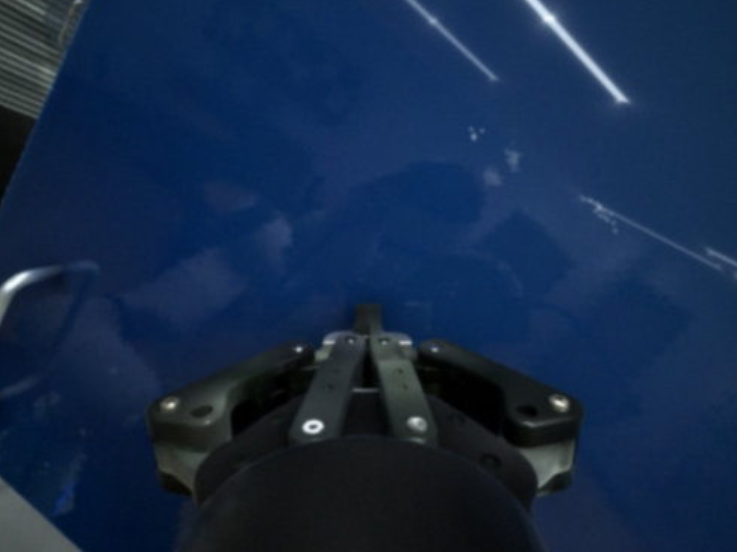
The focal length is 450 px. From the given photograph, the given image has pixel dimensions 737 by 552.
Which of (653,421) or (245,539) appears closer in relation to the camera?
(245,539)

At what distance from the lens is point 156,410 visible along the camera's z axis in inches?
5.00

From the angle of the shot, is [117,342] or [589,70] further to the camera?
[117,342]

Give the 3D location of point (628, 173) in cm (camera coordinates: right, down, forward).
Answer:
(10.5, -4.1, 18.1)

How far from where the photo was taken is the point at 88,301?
0.843ft

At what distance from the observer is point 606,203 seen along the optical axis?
7.27 inches

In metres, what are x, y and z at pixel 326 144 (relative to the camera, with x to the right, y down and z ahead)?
(-0.019, -0.061, 0.209)

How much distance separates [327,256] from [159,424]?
11.3 centimetres

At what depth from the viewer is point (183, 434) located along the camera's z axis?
12.3 cm

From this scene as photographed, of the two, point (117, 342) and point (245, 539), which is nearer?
point (245, 539)

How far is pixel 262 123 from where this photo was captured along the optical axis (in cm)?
21.5

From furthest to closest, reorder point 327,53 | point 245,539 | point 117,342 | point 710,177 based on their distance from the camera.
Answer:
point 117,342
point 327,53
point 710,177
point 245,539

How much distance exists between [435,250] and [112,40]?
0.625 feet

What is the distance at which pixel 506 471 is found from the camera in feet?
0.348

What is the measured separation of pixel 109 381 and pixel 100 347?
0.069ft

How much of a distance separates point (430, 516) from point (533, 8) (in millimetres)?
191

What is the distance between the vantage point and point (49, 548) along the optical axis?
0.780m

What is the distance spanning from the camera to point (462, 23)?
187mm

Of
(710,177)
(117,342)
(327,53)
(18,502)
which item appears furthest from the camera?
(18,502)

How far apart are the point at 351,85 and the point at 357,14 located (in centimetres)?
2.9

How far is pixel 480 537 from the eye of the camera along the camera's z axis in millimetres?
64

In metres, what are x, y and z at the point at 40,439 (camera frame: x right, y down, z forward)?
(-0.205, 0.102, 0.284)

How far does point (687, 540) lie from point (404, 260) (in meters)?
0.177
